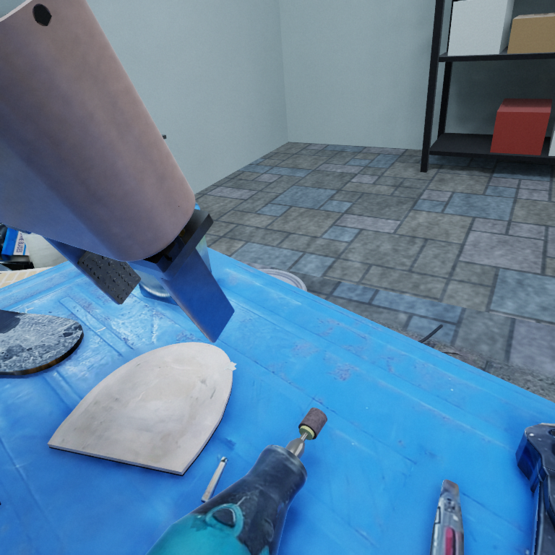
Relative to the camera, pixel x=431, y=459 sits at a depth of 0.247 meters.
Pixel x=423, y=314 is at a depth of 1.161 meters.
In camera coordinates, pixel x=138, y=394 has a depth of 0.301 meters.
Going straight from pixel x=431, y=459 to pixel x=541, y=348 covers 0.935 meters.
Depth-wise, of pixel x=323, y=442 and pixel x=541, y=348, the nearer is pixel x=323, y=442.
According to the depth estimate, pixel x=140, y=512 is 0.234 meters from the camera.
